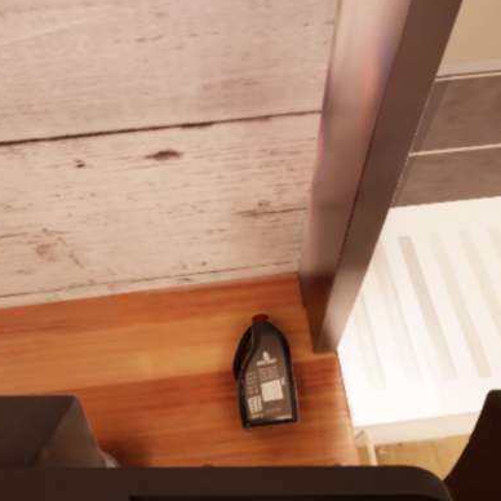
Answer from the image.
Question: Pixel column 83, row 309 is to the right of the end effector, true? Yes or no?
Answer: no

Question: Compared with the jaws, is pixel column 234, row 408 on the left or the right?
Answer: Left.

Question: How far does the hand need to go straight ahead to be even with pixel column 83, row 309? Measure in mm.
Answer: 96 millimeters or so.

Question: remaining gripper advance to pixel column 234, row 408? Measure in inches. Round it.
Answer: 2 inches ahead.

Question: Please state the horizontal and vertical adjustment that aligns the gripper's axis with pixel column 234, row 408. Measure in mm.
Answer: It's 16 millimeters left and 23 millimeters down.

